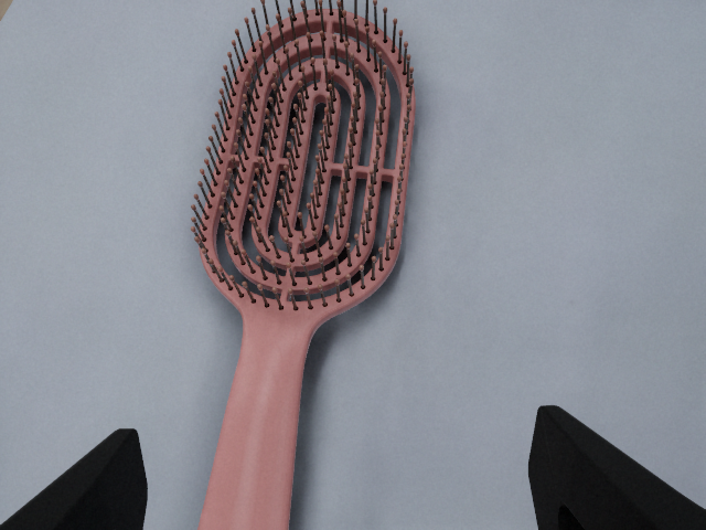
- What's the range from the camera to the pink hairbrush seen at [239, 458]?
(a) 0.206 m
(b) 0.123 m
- a
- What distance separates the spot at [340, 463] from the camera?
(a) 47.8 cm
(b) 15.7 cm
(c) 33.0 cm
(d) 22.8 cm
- d
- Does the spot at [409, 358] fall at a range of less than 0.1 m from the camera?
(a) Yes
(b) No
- b
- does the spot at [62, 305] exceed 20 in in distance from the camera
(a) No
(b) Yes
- a
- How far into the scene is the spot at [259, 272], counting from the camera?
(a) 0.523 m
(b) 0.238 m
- b
